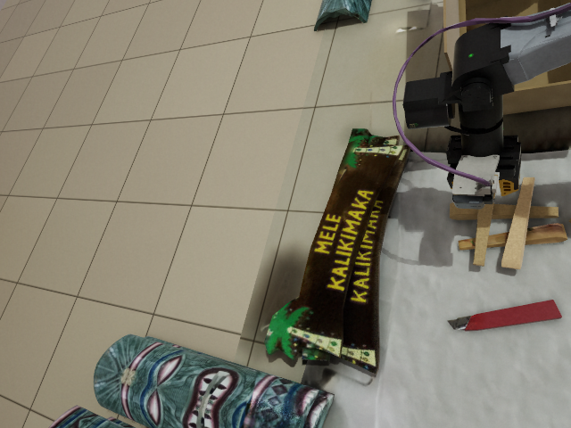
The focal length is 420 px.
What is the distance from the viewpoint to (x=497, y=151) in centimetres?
61.4

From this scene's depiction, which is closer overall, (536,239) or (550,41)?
(550,41)

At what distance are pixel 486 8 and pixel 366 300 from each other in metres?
0.76

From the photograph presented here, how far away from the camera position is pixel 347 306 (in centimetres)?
81.8

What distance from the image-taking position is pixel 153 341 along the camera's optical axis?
0.95 meters

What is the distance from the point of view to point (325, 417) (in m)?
0.75

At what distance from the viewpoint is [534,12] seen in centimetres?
94.1

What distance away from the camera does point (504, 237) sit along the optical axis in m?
0.76

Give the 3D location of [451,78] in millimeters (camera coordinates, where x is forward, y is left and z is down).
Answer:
(574, -226, -185)

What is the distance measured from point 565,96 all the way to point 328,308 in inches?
22.10

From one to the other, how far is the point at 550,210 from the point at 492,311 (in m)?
0.21

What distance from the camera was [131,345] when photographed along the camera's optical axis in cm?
94.2

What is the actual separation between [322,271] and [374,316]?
133mm

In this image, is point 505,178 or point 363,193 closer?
point 505,178

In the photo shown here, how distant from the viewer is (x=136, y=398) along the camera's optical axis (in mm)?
851

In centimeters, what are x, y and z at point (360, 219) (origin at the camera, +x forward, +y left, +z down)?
(86.4, -15.5, 1.2)
